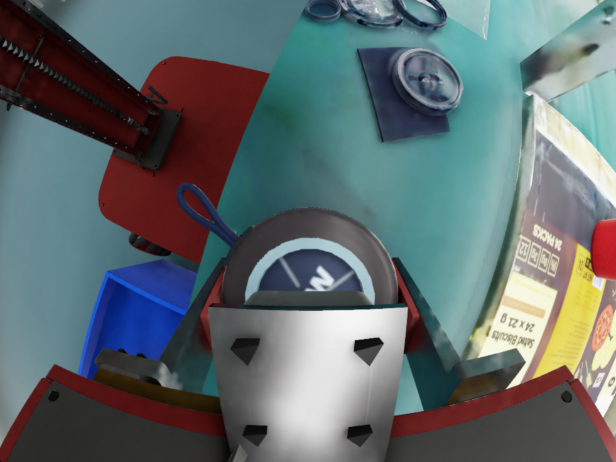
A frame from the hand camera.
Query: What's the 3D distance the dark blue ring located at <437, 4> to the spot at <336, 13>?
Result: about 0.126 metres
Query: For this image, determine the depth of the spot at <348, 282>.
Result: about 0.101 metres
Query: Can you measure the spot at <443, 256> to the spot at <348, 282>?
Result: about 0.150 metres
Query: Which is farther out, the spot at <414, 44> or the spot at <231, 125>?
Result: the spot at <231, 125>
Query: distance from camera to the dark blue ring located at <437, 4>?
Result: about 0.199 metres
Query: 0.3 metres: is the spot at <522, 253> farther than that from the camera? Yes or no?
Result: no
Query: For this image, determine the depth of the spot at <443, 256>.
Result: about 0.211 metres
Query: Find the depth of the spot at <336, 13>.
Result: about 0.200 metres
